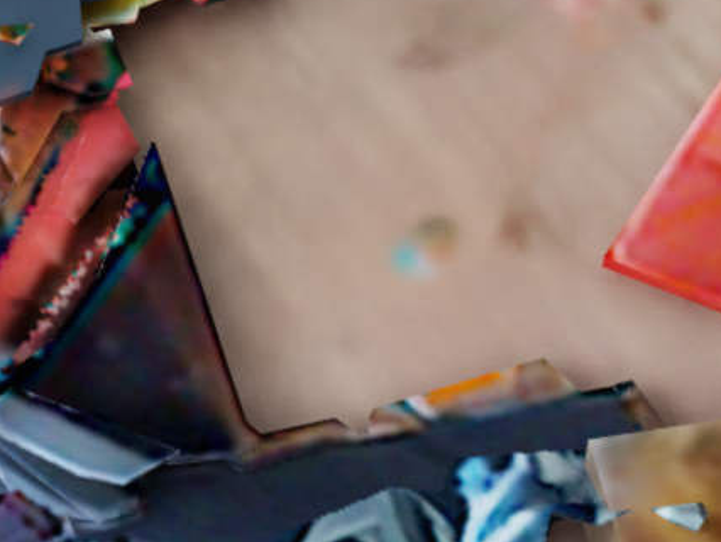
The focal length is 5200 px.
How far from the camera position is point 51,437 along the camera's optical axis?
493 mm

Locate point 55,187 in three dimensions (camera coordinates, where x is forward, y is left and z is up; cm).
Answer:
(52.7, 3.1, 0.9)

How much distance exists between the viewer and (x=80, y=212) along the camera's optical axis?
0.522 m

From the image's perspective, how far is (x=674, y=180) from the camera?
53.8 cm

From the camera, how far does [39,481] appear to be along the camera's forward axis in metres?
0.502

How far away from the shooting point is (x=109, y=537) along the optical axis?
1.638ft

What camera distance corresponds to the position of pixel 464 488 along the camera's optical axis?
50.7cm

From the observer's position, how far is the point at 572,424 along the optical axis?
0.516 metres

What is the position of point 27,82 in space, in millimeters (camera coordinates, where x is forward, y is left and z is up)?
(529, 34, 19)

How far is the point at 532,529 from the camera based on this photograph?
1.636ft

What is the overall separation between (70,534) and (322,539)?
2.4 centimetres

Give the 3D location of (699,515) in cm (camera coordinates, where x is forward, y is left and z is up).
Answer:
(50.0, -3.3, -2.3)

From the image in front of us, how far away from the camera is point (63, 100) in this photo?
0.534 meters
